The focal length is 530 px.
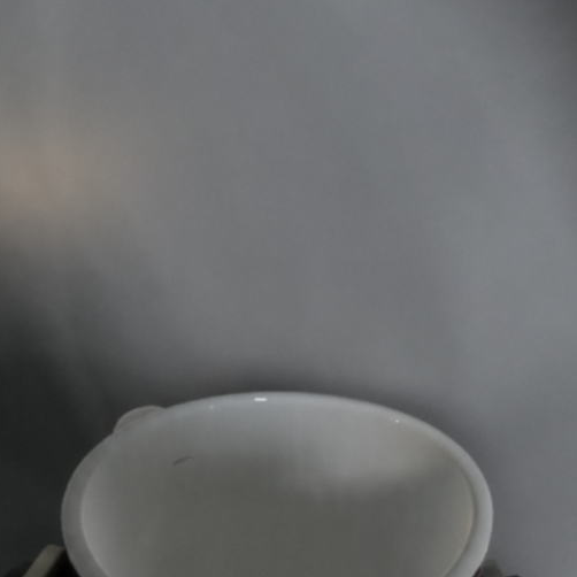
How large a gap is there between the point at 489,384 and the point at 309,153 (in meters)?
0.069

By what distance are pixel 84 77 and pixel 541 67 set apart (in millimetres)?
126

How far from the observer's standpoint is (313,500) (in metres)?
0.141

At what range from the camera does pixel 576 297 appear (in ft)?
0.348

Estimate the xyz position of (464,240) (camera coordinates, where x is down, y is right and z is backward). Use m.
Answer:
(-0.010, 0.039, -0.113)

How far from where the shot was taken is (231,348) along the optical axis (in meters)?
0.144

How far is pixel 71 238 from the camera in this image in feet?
0.521

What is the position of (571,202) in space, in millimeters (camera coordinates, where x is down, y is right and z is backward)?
(-16, 60, -101)

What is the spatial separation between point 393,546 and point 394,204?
0.089 m

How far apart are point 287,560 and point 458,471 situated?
74mm

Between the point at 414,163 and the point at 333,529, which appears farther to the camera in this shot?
the point at 333,529

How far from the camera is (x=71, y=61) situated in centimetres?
14.3

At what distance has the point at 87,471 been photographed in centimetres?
9.8

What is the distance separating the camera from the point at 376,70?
110mm

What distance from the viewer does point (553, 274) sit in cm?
10.7

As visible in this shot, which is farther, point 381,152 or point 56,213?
point 56,213

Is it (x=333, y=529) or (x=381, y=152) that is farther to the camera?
(x=333, y=529)
